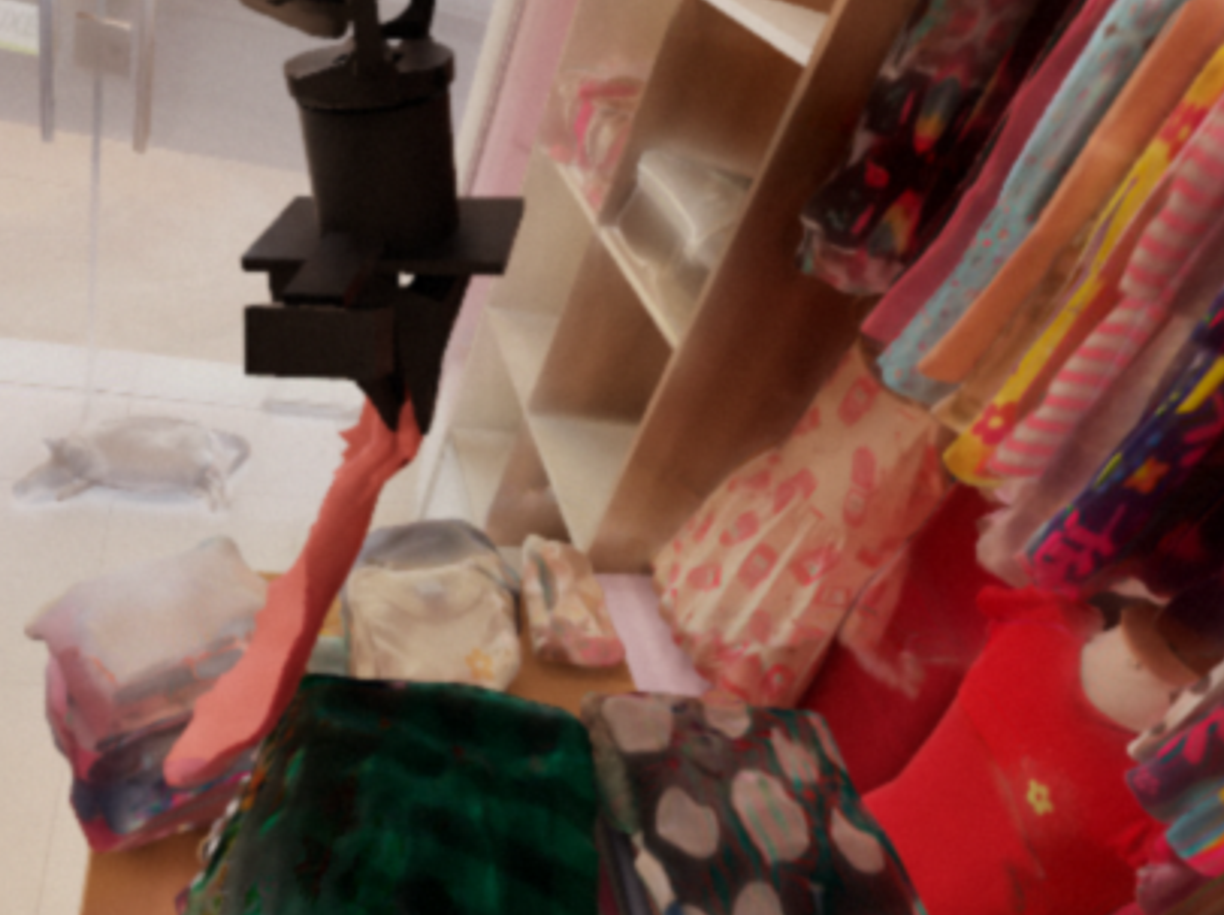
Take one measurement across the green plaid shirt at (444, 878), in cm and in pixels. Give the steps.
True size ≈ 20.7 cm
Endpoints: (206, 854), (597, 895)
Size in the image = √((597 - 206)² + (895 - 854)²) = 393 px
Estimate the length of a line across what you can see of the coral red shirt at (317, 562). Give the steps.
True size ≈ 18.5 cm
Endpoints: (197, 787), (389, 429)
Size in the image = √((389 - 197)² + (787 - 429)²) = 406 px
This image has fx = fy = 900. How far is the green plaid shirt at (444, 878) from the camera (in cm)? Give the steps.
Distance from the camera = focal length · true size / size in the image = 900 · 20.7 / 393 = 47.4 cm
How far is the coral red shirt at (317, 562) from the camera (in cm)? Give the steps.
Distance from the camera = focal length · true size / size in the image = 900 · 18.5 / 406 = 41.0 cm
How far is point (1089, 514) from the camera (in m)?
0.74
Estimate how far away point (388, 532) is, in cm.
110.0
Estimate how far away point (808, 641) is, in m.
1.23
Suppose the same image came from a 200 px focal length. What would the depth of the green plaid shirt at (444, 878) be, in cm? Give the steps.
Distance from the camera = focal length · true size / size in the image = 200 · 20.7 / 393 = 10.5 cm
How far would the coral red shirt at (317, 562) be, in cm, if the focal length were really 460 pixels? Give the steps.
Distance from the camera = focal length · true size / size in the image = 460 · 18.5 / 406 = 21.0 cm
